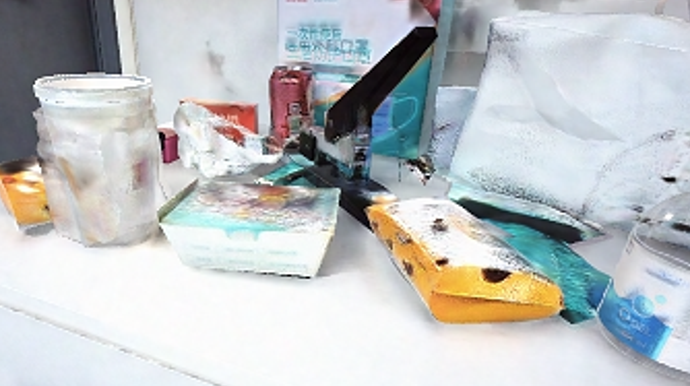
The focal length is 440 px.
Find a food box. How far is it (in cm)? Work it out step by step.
Pixel: (205, 240)
Opposite edges: (157, 221), (334, 234)
Apparent span = √((334 - 157)² + (234 - 221)²) = 177 px
True span ≈ 13.2 cm
Depth = focal length · true span / apparent span = 440 · 13.2 / 177 = 32.8 cm
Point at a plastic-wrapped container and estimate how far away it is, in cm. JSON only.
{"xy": [108, 120], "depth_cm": 31.1}
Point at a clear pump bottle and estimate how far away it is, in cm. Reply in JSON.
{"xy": [676, 281], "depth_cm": 23.6}
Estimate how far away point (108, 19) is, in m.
0.98
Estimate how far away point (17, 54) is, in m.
1.00
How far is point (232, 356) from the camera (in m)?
0.26
